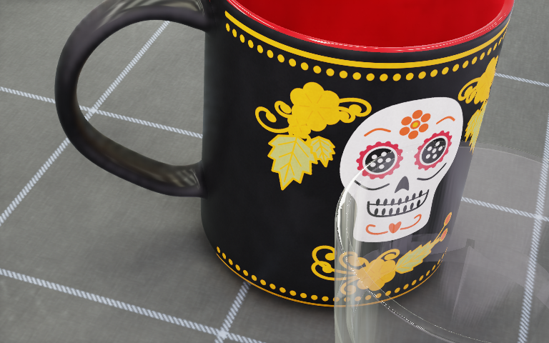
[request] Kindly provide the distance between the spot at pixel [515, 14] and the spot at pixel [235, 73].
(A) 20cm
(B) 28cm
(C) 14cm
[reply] B
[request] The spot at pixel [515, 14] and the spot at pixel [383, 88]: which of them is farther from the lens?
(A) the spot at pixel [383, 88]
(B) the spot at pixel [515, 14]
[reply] B
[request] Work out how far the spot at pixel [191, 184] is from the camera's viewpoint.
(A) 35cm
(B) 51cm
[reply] A
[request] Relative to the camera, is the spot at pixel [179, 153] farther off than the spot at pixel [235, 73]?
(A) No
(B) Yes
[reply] B
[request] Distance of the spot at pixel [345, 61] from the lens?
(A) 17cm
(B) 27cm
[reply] B
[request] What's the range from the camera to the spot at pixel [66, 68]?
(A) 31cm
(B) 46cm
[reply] A
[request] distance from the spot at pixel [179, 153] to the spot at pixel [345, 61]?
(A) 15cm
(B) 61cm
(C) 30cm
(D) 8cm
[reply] A
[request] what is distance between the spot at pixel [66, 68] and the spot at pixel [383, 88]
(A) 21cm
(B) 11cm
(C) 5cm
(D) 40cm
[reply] B
